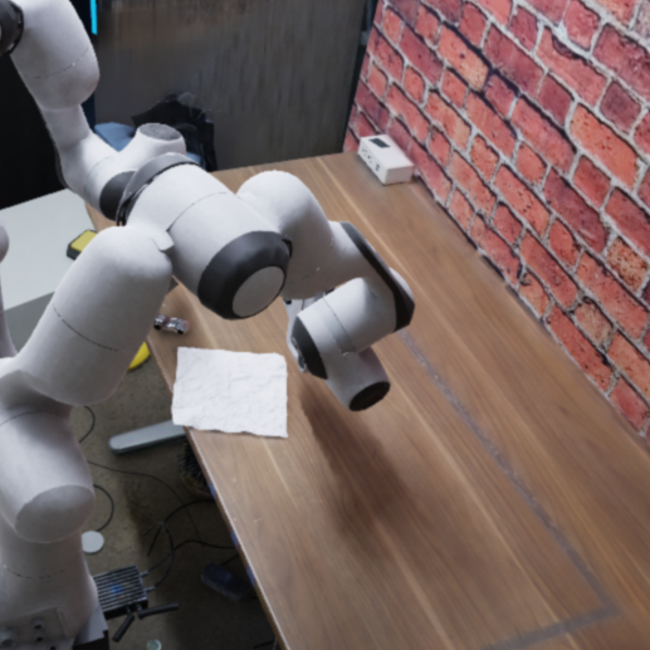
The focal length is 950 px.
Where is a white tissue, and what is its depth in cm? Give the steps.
Position in the image: (214, 395)
Opposite edges: (173, 387), (286, 395)
Span in the image = √((286 − 173)² + (395 − 387)²) = 113 px
Actual span ≈ 19.7 cm
Depth = focal length × actual span / span in the image = 950 × 19.7 / 113 = 165.6 cm
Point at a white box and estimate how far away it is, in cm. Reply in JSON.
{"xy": [377, 154], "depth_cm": 218.1}
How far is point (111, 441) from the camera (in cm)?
267.9
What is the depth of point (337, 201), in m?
2.117
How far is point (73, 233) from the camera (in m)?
2.926
